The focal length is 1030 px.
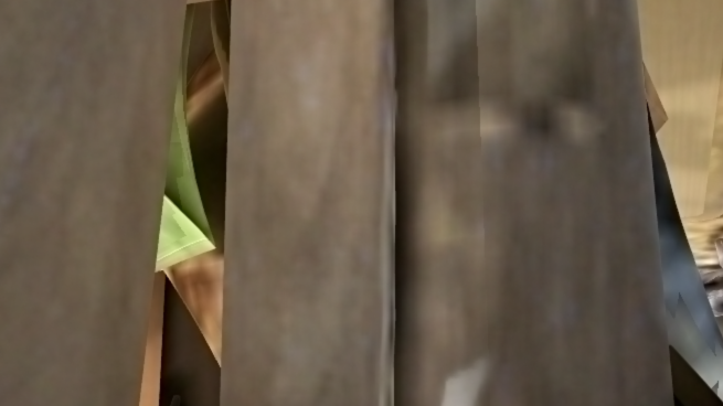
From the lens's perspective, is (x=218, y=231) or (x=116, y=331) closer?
(x=116, y=331)

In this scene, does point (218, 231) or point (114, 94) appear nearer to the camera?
point (114, 94)

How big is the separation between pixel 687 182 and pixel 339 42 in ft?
2.193

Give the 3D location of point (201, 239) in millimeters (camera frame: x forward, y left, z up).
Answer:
(314, 49, -11)

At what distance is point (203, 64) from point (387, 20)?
34.3cm

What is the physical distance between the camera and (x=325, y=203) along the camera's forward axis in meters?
0.133

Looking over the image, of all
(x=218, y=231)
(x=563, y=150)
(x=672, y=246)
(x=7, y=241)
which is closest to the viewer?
(x=7, y=241)

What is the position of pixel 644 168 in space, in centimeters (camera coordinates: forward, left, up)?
(14.8, -4.0, 0.5)

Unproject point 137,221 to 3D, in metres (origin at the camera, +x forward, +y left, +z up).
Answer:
(0.137, 0.030, -0.002)

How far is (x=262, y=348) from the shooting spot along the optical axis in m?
0.123

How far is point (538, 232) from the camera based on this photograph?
0.134m

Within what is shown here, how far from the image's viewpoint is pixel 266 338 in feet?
0.406

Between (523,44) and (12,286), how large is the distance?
0.075 meters

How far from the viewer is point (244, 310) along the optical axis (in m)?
0.123

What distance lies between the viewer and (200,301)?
1.511 feet

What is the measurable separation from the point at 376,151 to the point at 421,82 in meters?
0.014

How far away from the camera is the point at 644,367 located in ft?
0.440

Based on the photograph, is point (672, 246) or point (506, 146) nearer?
point (506, 146)

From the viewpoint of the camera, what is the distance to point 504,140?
13.9cm

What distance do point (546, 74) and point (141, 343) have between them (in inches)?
2.59

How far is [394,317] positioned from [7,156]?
0.053m

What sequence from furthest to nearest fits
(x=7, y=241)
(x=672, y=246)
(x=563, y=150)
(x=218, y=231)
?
(x=218, y=231) > (x=672, y=246) > (x=563, y=150) > (x=7, y=241)

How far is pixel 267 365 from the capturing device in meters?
0.123
